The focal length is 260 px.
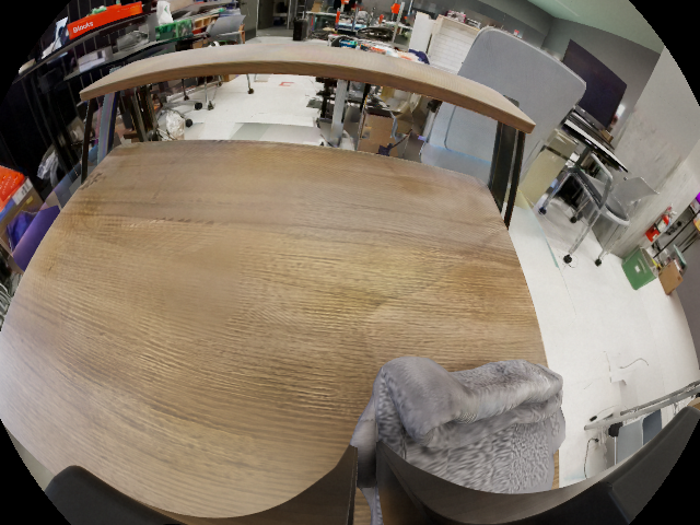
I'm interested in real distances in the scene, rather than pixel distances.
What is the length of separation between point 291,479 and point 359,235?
21.4 centimetres

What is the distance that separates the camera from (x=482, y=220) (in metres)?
0.30

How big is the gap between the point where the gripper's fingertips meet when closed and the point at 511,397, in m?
0.09

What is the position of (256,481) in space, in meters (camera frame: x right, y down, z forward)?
(-0.061, 0.143, 0.122)

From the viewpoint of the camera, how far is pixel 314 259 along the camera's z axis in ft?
0.75

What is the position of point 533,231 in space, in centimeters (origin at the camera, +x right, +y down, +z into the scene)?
(124.0, -21.1, 148.0)

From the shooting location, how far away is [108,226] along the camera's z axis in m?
0.21

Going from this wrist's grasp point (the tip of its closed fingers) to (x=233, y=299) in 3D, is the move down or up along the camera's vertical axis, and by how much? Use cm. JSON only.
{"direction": "up", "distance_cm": 5.4}

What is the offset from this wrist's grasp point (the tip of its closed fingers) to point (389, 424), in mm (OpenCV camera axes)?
(11, -10, 4)

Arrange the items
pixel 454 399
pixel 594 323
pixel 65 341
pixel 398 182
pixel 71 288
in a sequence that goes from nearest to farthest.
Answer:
pixel 454 399 < pixel 65 341 < pixel 71 288 < pixel 398 182 < pixel 594 323

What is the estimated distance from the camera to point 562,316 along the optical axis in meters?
1.11

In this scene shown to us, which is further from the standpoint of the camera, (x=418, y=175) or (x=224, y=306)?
(x=418, y=175)

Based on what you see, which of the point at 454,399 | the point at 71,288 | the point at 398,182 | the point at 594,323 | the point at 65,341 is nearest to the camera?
the point at 454,399

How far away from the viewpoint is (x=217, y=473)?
0.392ft

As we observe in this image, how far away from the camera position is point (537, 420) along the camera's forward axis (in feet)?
0.43

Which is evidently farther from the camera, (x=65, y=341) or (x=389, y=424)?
(x=65, y=341)

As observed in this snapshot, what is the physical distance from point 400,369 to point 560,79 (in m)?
0.99

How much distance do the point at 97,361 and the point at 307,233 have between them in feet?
0.75

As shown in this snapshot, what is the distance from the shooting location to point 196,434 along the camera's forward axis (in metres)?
0.13

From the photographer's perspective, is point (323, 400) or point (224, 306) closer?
point (323, 400)

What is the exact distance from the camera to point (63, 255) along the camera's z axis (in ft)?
0.58

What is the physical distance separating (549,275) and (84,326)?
1832 mm

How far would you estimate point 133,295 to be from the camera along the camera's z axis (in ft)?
0.58

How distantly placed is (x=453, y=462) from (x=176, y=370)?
0.20 meters

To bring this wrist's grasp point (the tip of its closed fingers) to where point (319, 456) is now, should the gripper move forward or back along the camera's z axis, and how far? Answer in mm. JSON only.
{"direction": "forward", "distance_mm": 42}

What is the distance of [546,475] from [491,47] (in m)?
0.94

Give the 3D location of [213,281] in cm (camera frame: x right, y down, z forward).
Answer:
(-11.4, 1.6, 20.1)
